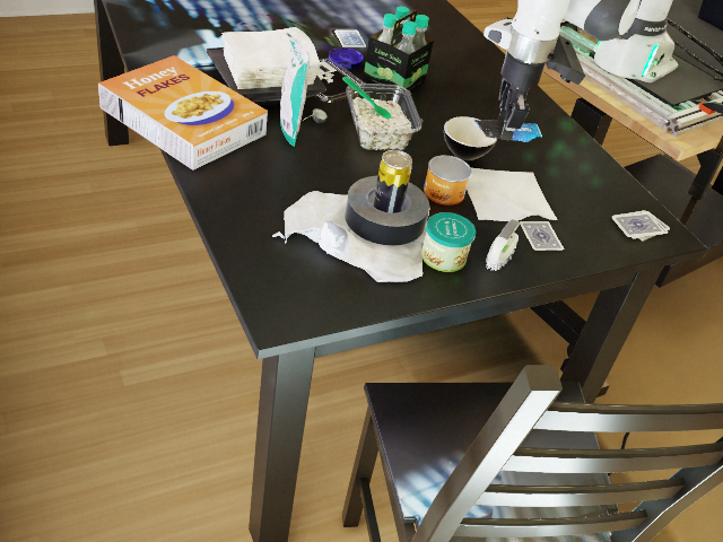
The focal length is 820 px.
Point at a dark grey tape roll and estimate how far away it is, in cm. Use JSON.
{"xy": [417, 202], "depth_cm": 153.8}
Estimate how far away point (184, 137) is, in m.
1.575
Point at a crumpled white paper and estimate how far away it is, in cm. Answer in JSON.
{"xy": [321, 227], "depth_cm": 152.0}
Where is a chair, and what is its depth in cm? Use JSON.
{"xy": [507, 490], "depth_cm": 116.7}
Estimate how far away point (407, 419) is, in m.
1.573
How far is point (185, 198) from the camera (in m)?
1.542
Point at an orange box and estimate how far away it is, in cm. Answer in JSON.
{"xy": [140, 99], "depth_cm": 165.1}
